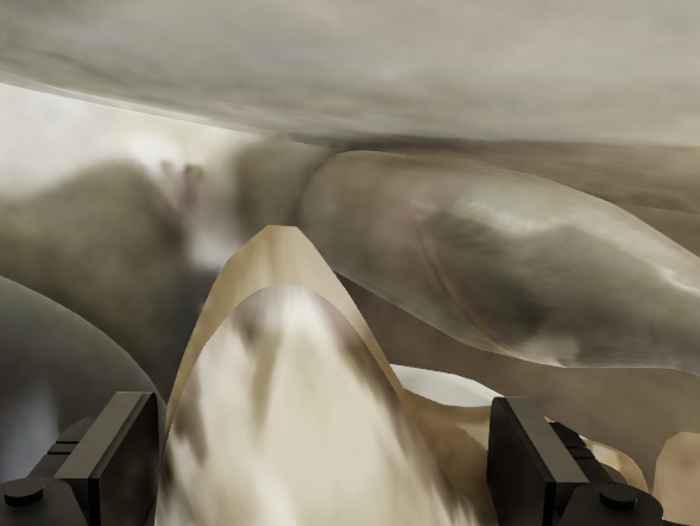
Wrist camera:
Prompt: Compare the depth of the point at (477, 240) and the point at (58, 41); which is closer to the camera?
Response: point at (58, 41)

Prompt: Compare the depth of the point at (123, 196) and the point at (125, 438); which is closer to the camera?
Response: point at (125, 438)

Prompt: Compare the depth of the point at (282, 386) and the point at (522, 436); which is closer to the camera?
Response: point at (522, 436)

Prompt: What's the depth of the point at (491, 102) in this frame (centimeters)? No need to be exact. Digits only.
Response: 14

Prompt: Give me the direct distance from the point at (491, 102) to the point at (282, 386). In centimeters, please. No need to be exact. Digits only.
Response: 7

